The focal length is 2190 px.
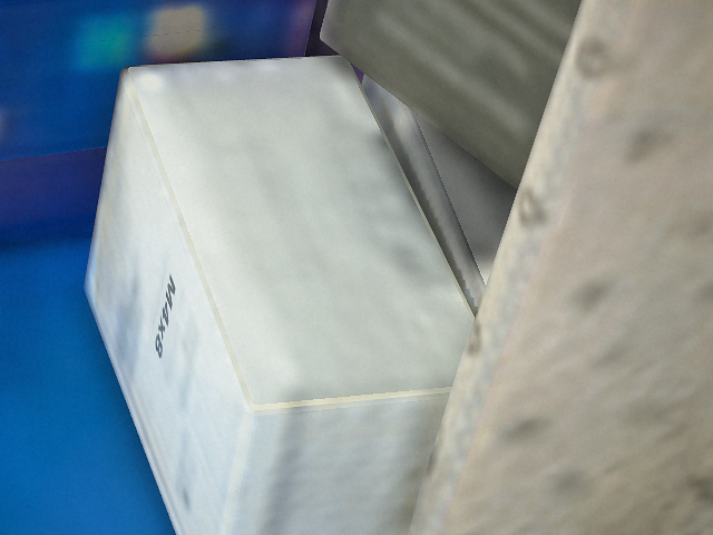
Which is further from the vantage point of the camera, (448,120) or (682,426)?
(448,120)

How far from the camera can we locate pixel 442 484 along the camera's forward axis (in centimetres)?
58.3

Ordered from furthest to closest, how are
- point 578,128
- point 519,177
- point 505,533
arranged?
1. point 519,177
2. point 505,533
3. point 578,128

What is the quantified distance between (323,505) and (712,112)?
0.541 ft

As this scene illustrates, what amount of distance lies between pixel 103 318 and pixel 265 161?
89 mm

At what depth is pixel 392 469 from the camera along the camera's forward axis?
60.1 centimetres

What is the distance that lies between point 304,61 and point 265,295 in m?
0.11

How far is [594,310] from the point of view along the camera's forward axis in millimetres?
548

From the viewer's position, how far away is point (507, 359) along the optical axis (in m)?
0.55

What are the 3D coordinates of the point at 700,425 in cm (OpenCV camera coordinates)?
(9.2, 4.2, 58.7)

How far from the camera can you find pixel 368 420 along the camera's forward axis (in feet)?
1.92

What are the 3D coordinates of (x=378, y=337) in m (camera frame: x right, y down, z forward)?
(0.006, 0.019, 0.596)

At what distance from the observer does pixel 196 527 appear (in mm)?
622

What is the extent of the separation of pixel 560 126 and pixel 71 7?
21.0 cm

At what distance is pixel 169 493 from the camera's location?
64.4 cm

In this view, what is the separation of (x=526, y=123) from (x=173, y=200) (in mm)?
105

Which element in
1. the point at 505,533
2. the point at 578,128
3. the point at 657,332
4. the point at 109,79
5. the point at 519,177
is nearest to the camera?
the point at 578,128

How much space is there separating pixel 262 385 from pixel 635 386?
3.84 inches

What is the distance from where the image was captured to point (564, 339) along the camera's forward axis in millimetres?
552

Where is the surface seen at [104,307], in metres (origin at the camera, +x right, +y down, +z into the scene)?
(-0.079, 0.012, 0.690)

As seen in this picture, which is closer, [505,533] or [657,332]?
[657,332]

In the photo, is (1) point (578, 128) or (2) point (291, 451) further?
(2) point (291, 451)

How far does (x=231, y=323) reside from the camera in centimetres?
58.9
